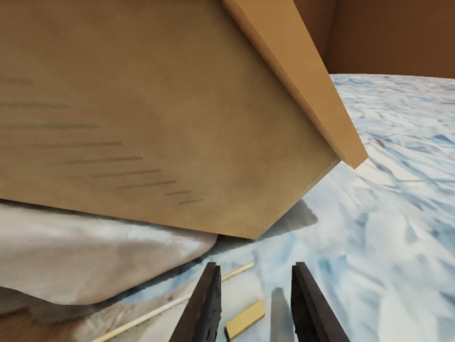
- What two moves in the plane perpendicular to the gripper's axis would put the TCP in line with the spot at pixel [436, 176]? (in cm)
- Move the gripper 19.3cm to the right and 3.9cm up.
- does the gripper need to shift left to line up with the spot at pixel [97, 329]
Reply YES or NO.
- YES.
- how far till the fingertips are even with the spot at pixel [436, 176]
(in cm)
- 10.4cm or so.
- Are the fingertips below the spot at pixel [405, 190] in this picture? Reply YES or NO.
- YES.
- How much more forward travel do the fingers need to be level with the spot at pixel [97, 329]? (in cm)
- Approx. 0.5cm.
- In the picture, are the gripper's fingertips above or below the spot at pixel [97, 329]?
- In the picture, the gripper's fingertips are above the spot at pixel [97, 329].
